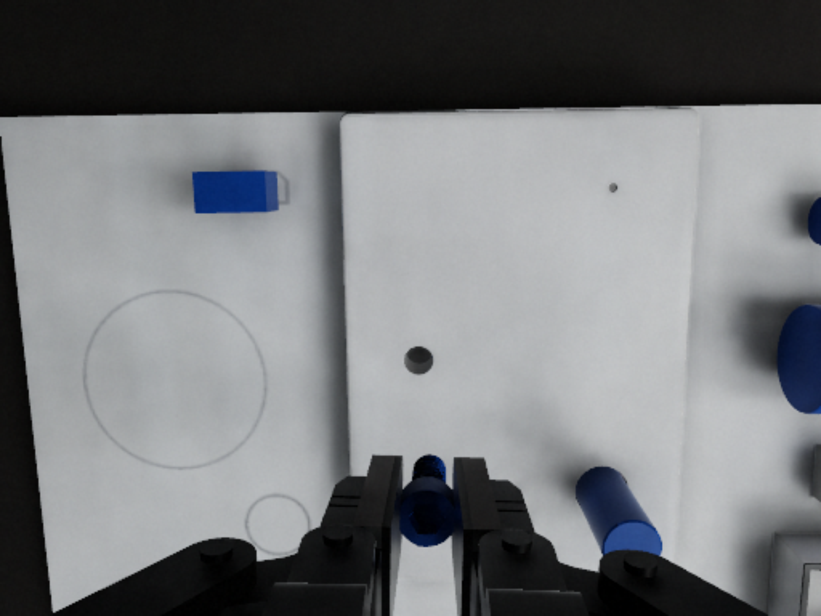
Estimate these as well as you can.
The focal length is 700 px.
Q1. Which way, and how far, should the hand shift sideways to be centered on the blue cylinder located at [626, 528], in centimetres? Return JSON. Positive means left.
A1. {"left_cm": -5.4}

Q2. Need depth of the blue cylinder located at [626, 528] from the camera. (in centimetres) Return JSON.
A2. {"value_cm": 19.0}

